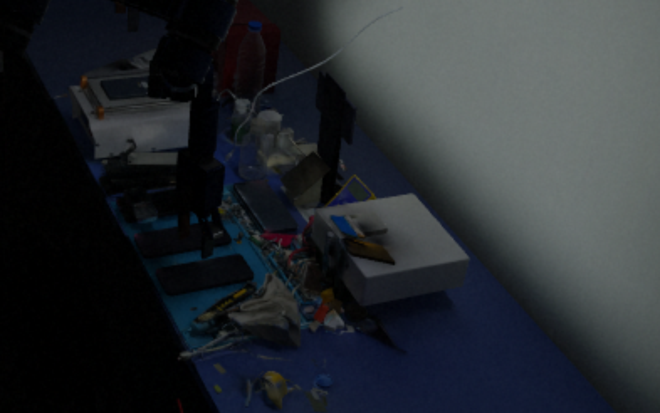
Input: Is it the white box seen at <424, 272> or the clear bottle seen at <252, 165> that's farther from the camera? Format: JSON
Output: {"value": "clear bottle"}
Input: Is it the white screen separator machine seen at <162, 118> or the beige cloth rag seen at <284, 324> that's farther from the camera? Format: JSON
Output: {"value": "white screen separator machine"}
Input: Tell me how far into the scene the repair mat seen at <207, 296> sits, measured from the camera. Give it in m. Format: JSON
Output: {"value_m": 2.05}
Input: The beige cloth rag seen at <284, 324> is how far from the repair mat seen at <207, 296> in m? Format: JSON
Output: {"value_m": 0.18}
